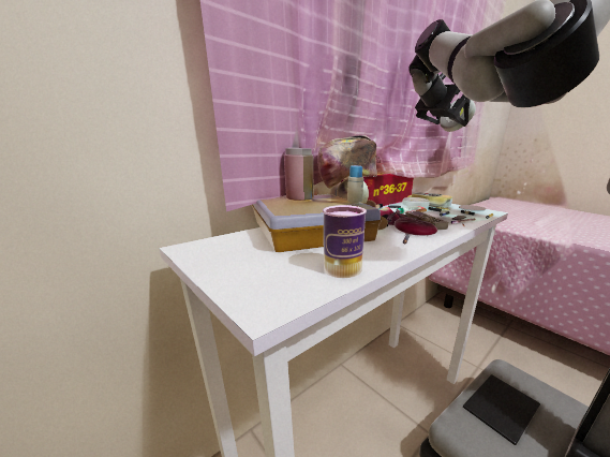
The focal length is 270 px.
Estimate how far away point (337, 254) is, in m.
0.419
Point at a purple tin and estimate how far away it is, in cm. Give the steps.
Position in the image: (350, 244)
Edges: (344, 216), (344, 277)
Apparent size = 277 - 216 = 61 px
Physical size ≈ 9.9 cm
Depth = focal length · physical size / apparent size = 270 · 9.9 / 61 = 43.8 cm
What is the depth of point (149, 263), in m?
0.592
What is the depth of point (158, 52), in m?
0.502
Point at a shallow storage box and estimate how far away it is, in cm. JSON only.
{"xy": [279, 244], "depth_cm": 51.8}
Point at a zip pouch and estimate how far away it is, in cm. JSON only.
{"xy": [340, 152], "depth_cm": 74.4}
